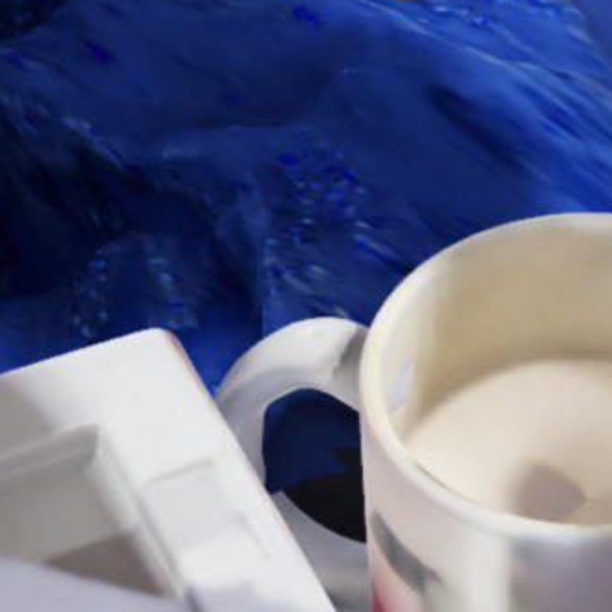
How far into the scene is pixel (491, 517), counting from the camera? 55.1 centimeters
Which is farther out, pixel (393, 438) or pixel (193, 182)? pixel (193, 182)
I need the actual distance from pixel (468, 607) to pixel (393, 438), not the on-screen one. 3.5 centimeters
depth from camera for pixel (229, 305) 68.0 centimeters
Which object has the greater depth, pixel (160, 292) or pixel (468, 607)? pixel (160, 292)
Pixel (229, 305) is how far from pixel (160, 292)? 1.6 centimeters
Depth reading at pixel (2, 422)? 58.4 centimeters
